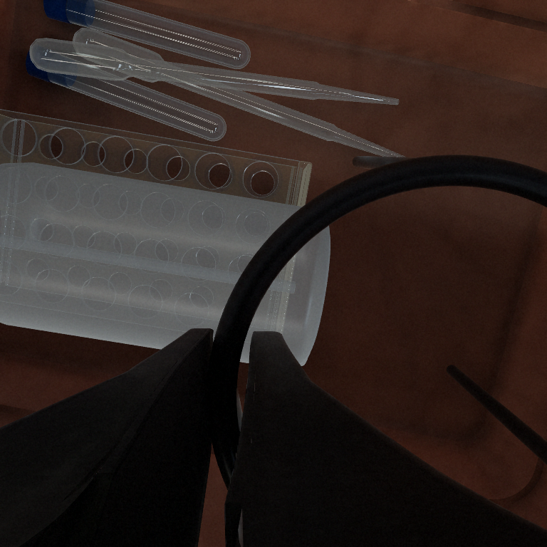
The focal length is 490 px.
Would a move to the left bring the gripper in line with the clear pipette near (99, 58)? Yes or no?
yes
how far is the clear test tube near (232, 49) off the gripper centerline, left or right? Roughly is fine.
Close to 1 centimetre to the left.
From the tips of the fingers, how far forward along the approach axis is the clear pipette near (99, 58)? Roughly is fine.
Roughly 13 centimetres.
